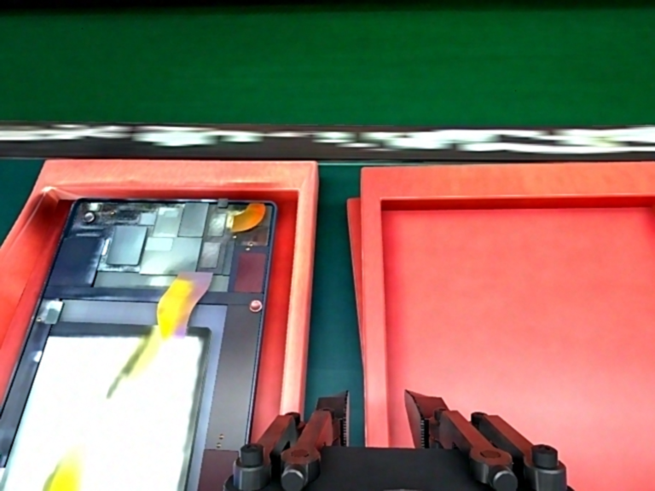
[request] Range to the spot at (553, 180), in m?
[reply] 0.298 meters
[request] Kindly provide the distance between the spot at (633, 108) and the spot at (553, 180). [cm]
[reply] 18.1 centimeters
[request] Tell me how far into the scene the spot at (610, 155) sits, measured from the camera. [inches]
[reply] 14.6 inches
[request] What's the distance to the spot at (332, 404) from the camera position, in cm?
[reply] 18.9 centimeters
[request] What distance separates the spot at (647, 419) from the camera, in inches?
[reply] 9.6 inches
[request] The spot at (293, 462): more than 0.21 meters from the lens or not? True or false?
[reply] false
